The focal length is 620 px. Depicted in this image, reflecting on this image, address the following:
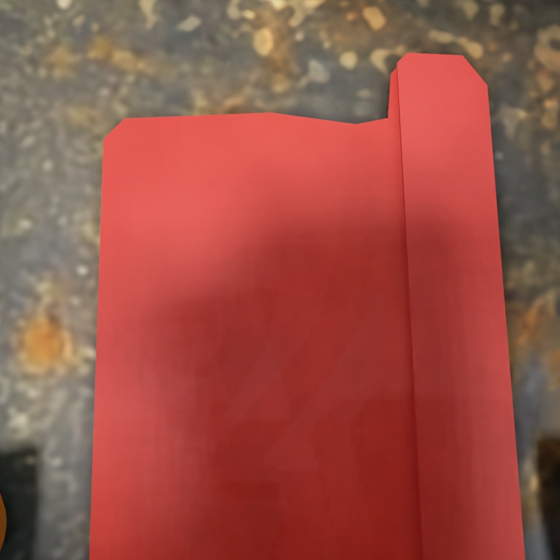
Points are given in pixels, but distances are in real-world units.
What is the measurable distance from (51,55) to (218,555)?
0.100 meters

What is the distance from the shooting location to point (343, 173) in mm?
114

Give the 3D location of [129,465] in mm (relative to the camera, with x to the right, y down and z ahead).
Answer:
(-26, 32, 107)

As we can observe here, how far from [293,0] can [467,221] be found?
5.7 cm

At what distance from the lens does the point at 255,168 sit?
0.377 feet

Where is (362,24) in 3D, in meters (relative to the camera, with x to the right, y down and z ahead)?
(0.016, -0.051, 0.122)

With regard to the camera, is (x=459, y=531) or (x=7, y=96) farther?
(x=7, y=96)

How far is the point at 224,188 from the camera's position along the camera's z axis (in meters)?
0.114

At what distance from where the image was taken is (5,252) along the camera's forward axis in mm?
117

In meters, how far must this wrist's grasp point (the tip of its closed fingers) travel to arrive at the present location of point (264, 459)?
0.013

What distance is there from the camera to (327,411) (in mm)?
107

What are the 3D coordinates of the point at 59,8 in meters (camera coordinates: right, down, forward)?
(-0.045, -0.055, 0.125)

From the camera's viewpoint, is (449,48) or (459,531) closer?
(459,531)

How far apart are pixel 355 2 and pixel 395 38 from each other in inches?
0.44

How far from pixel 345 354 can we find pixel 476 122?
49 millimetres

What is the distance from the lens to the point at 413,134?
11.3cm

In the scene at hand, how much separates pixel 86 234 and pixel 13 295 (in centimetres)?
1.8

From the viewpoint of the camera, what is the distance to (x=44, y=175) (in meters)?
0.119

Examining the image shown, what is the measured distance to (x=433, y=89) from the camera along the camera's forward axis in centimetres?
11.4

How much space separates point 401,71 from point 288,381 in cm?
6.1

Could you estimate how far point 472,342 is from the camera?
4.17 inches

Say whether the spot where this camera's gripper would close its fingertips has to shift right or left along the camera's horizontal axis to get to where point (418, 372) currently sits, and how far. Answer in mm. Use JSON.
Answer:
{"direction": "right", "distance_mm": 24}

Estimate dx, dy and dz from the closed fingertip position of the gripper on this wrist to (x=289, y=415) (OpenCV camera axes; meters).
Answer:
(0.001, -0.008, 0.014)
